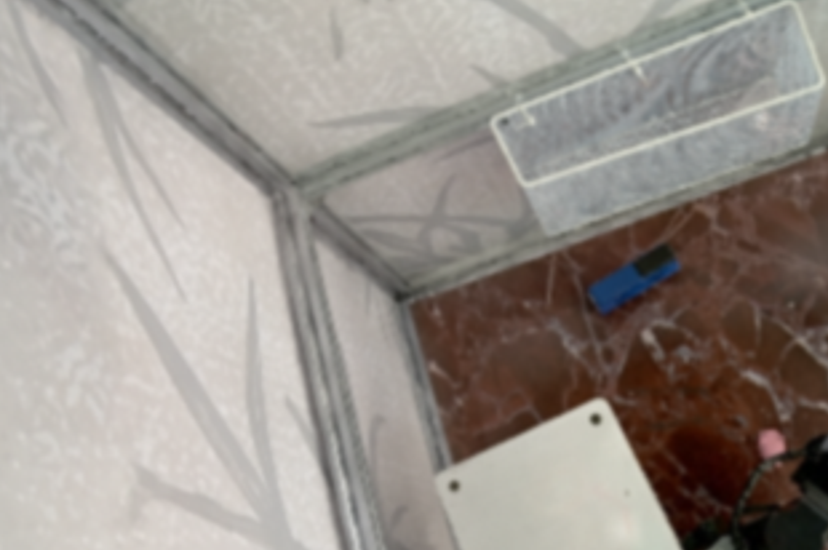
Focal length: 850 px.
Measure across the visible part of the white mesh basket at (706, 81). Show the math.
True span: about 34.5 cm
Edge pixels: (523, 190), (814, 48)
Span in the image = sqrt((814 - 523)^2 + (190 - 48)^2) = 324 px
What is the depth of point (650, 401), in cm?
119.7
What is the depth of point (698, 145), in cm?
94.7
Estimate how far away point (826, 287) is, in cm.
117.3
